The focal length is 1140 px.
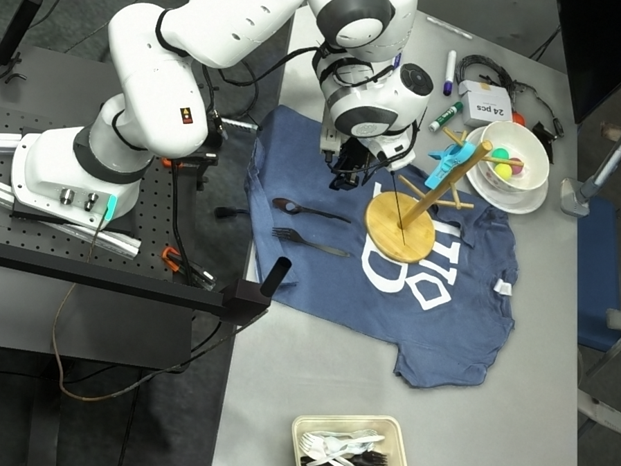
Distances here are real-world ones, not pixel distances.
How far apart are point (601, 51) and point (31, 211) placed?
128.1 centimetres

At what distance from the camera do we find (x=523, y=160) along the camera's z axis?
2.593 meters

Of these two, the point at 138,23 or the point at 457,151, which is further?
the point at 457,151

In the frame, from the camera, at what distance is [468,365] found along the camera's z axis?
229.3 cm

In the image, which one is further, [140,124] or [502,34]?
[502,34]

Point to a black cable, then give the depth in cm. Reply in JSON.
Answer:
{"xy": [483, 60], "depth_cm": 271.5}

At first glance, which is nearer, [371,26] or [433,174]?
[371,26]

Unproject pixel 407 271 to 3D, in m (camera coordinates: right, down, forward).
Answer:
(0.200, 0.079, 2.341)

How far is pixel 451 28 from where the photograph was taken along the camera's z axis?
2722 millimetres

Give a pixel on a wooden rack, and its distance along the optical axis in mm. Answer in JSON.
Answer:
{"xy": [385, 226], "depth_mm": 2354}

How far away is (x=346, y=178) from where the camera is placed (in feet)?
7.067

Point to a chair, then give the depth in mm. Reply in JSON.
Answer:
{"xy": [613, 417], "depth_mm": 2487}

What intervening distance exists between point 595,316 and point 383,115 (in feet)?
3.883

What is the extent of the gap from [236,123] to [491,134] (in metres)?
0.837

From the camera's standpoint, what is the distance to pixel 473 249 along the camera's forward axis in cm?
243.7

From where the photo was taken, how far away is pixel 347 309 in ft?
7.325

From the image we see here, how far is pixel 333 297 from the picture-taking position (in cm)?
223.5

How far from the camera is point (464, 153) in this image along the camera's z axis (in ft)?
6.954

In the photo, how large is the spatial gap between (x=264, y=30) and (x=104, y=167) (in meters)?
0.416

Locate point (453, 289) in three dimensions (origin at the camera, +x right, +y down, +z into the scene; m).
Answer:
(0.299, 0.117, 2.370)

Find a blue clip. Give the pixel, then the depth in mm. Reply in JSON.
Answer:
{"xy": [454, 155], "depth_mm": 2130}
